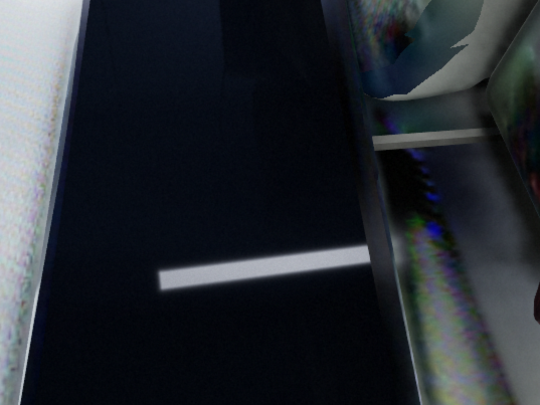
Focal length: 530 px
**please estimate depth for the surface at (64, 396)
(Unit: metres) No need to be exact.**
Approximately 0.08 metres.

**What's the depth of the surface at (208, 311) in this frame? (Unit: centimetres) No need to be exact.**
Approximately 9 centimetres.

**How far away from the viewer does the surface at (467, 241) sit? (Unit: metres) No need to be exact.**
Approximately 0.12 metres.

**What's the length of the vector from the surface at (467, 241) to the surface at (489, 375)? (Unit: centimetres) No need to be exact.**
Approximately 3 centimetres.

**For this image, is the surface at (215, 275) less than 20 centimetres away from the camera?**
Yes.

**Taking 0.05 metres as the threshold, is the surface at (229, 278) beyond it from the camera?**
Yes.

